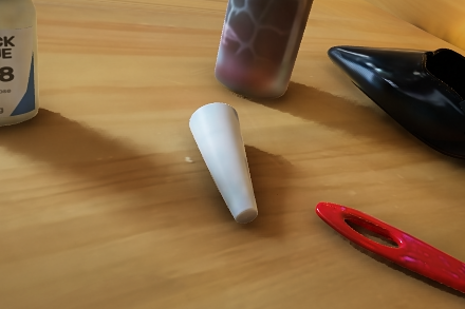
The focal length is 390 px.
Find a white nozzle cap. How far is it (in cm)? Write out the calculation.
Position in the image: (221, 119)
Opposite edges: (209, 170), (246, 156)
Size in pixels = √((246 − 209)² + (170 − 156)²) = 40 px
Actual size ≈ 1.7 cm
Depth = focal length × actual size / size in pixels = 390 × 1.7 / 40 = 16.6 cm
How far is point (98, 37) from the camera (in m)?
0.260
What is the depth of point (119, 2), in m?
0.332
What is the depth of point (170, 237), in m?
0.133
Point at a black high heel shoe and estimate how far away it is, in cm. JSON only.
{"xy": [439, 97], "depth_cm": 23.5}
